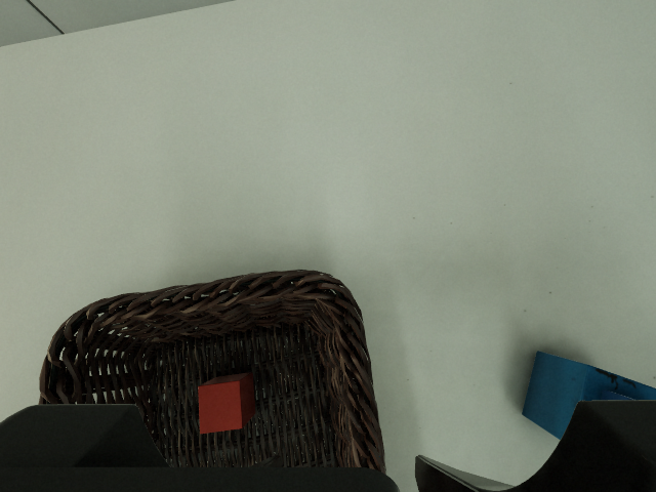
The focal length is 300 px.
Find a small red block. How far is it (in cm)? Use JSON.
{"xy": [215, 405], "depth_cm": 19.4}
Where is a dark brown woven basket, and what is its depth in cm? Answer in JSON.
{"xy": [267, 314], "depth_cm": 21.5}
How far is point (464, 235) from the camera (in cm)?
24.9
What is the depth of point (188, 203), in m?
0.267
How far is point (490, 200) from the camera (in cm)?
25.3
